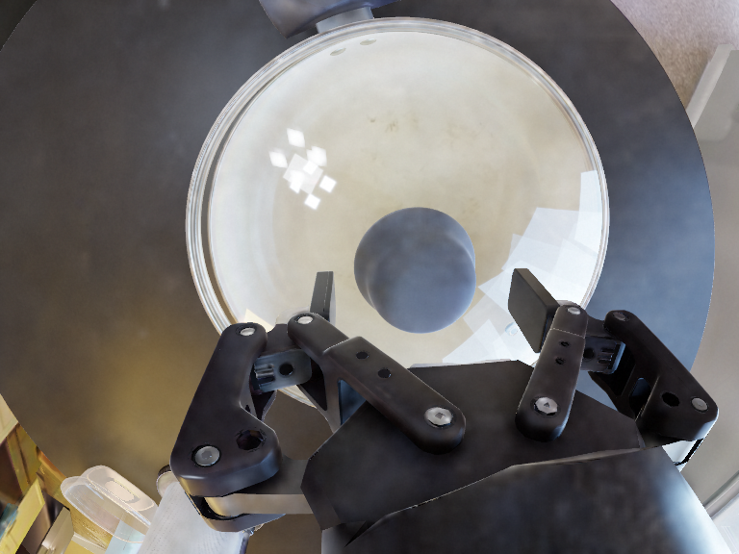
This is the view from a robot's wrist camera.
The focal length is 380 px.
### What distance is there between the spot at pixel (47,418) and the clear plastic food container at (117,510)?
0.223 m

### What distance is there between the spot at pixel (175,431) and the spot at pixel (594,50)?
0.586 m

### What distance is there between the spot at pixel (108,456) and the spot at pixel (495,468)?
0.605 m

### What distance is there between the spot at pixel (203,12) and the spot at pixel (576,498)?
0.332 m

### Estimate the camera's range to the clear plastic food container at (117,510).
0.492 m

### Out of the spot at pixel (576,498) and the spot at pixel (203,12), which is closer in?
the spot at pixel (576,498)

